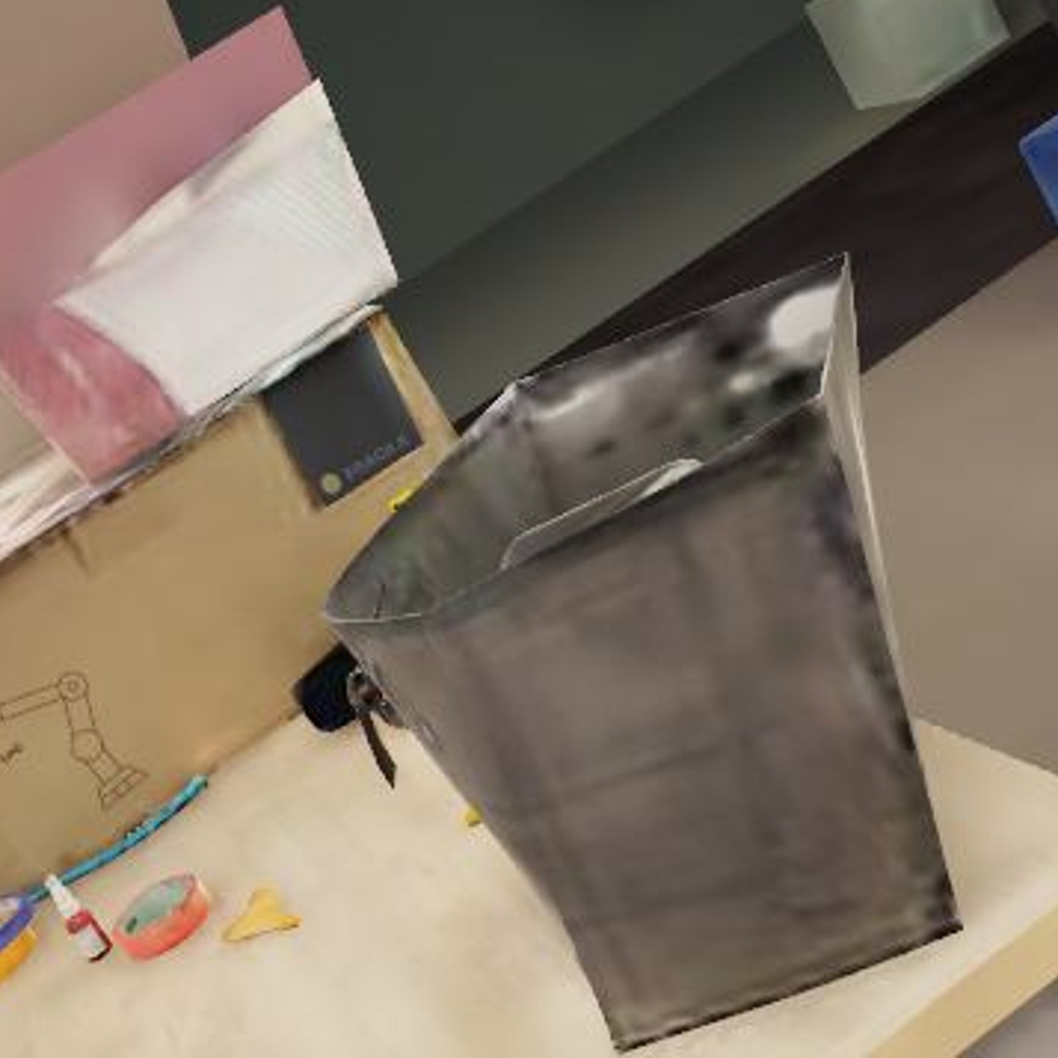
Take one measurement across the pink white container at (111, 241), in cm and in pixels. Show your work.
Real span ≈ 33.0 cm
Edges: (79, 127), (237, 390)
Span in the image = √((237 - 79)² + (390 - 127)²) = 307 px
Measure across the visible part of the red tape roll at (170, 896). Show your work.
Real span ≈ 9.0 cm
Edges: (120, 945), (204, 889)
Span in the image = √((204 - 120)² + (945 - 889)²) = 101 px
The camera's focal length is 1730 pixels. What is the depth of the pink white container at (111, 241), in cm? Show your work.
Distance = focal length × real span / span in the image = 1730 × 33.0 / 307 = 186.0 cm
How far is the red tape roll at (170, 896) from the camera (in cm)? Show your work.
Distance = focal length × real span / span in the image = 1730 × 9.0 / 101 = 154.2 cm
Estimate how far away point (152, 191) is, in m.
1.873
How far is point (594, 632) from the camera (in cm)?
102.0
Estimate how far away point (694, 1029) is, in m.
1.056
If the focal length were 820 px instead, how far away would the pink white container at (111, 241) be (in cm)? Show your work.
Distance = focal length × real span / span in the image = 820 × 33.0 / 307 = 88.1 cm
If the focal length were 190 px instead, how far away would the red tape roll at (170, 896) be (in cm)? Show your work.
Distance = focal length × real span / span in the image = 190 × 9.0 / 101 = 16.9 cm
